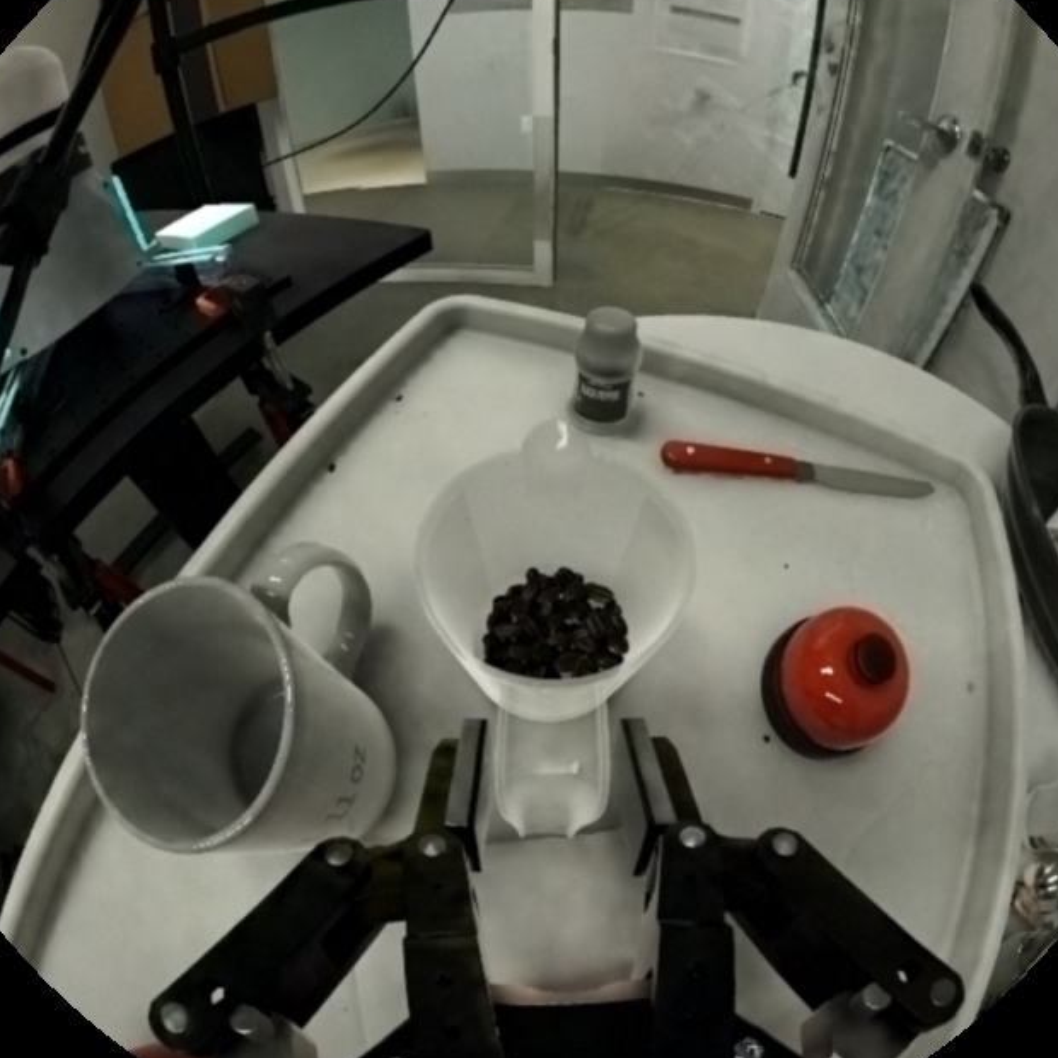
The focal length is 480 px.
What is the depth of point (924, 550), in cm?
22.7
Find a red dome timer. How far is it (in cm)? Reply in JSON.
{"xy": [860, 695], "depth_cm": 14.5}
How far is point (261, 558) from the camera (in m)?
0.230
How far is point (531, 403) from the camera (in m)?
0.302
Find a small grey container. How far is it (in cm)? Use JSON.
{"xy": [603, 350], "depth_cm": 24.2}
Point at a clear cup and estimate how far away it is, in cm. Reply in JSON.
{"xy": [596, 511], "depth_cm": 17.6}
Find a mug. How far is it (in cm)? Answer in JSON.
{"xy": [166, 680], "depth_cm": 12.6}
